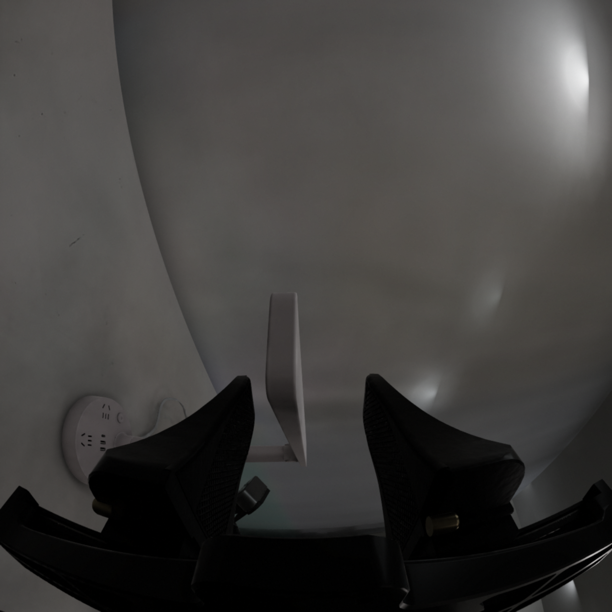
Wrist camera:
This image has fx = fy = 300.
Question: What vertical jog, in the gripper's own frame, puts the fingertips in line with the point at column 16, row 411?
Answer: Target offset 11.7 cm down.

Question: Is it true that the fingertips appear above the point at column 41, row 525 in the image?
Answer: Yes.

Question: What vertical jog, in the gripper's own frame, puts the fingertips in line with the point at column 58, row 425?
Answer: Target offset 17.2 cm down.

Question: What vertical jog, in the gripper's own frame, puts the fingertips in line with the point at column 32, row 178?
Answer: Target offset 15.2 cm up.

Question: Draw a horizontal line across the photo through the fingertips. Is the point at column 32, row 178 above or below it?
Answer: The point at column 32, row 178 appears above the fingertips in the photo.

